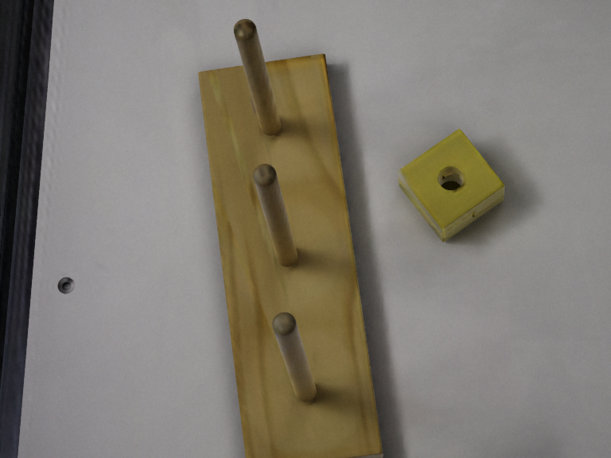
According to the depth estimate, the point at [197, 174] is 1.4 meters from the camera.
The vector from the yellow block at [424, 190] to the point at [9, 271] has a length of 0.3 meters.
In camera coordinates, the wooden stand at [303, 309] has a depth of 1.4 meters.
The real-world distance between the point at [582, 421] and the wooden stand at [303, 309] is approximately 0.2 meters.
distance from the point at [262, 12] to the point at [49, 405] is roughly 0.3 meters
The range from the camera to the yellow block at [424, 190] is 1.4 meters.
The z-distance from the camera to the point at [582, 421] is 1.4 meters.
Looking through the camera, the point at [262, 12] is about 1.5 meters away.
